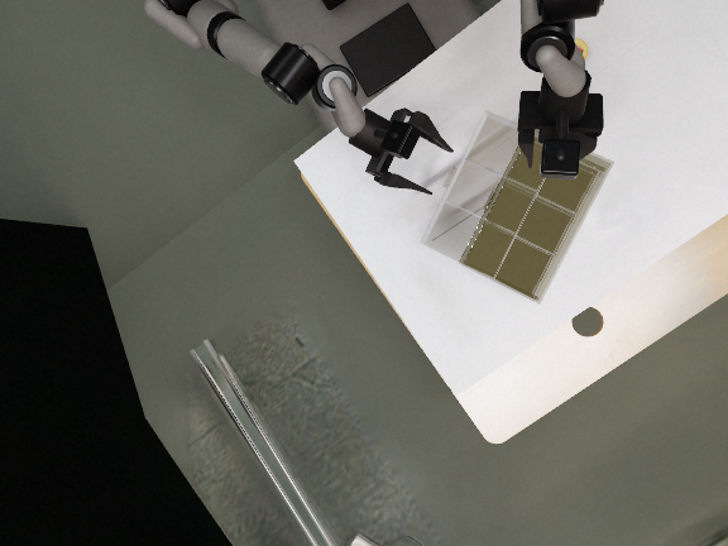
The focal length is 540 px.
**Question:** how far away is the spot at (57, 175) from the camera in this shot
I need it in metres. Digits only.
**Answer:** 1.76

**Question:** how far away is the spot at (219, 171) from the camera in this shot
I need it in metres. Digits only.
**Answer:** 1.63

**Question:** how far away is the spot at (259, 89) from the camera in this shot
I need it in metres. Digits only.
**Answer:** 1.61

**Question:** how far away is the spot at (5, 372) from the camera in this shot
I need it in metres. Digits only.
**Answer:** 1.30

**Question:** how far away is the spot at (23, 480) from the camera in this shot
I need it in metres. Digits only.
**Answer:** 1.24

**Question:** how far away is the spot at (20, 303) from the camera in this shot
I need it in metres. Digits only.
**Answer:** 1.41

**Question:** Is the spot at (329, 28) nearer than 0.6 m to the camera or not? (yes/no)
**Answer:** No.

